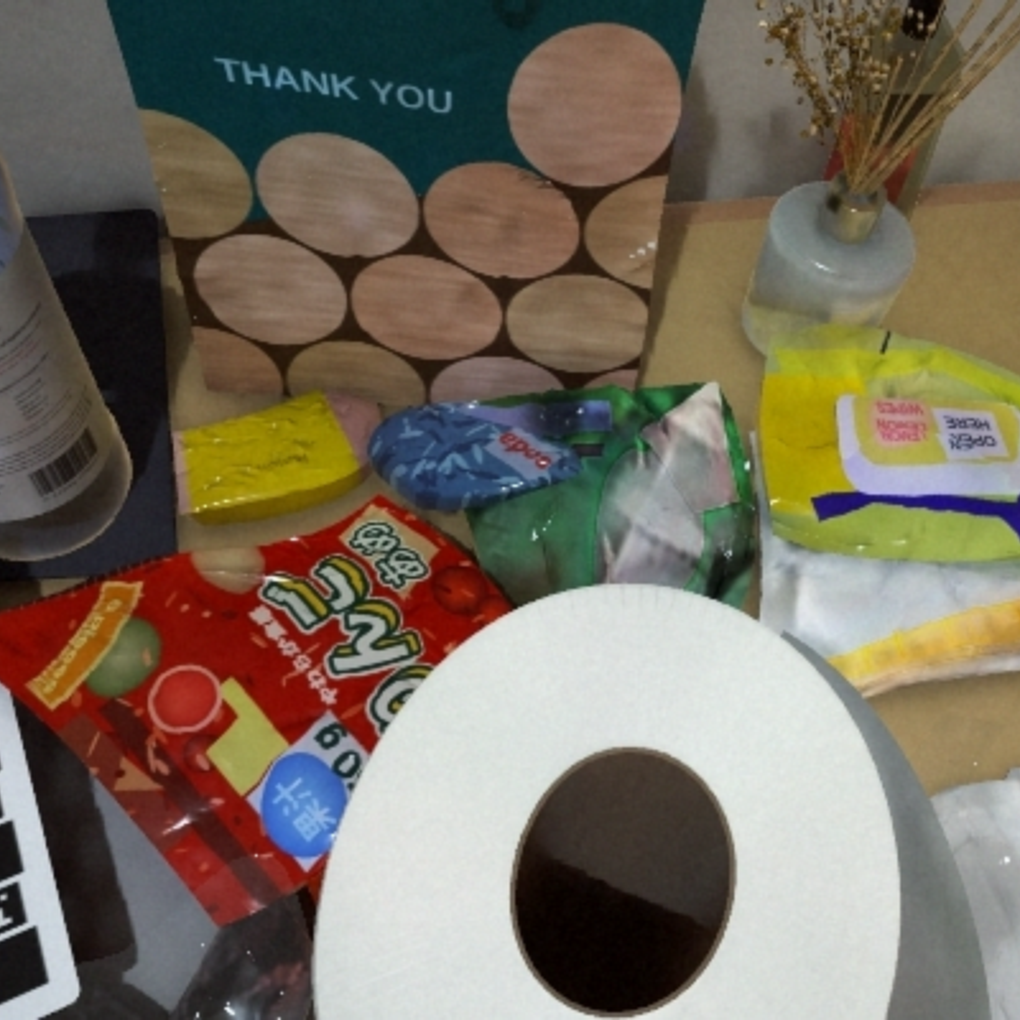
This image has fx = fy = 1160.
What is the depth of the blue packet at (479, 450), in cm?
55.6
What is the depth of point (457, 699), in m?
0.214
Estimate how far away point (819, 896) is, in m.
0.204
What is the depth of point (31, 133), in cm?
57.5
